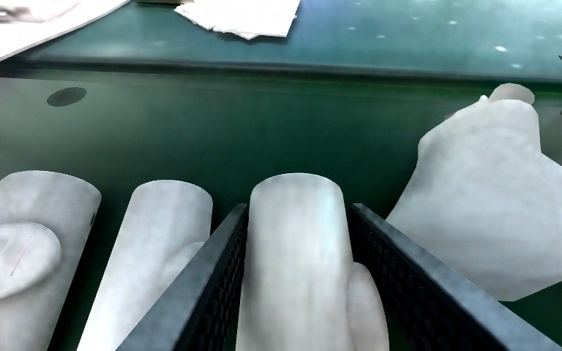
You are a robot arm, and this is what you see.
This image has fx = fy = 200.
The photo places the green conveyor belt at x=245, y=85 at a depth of 23.6 cm.
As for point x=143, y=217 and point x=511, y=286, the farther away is point x=143, y=217.
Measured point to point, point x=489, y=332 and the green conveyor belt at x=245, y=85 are 25.3 cm apart.
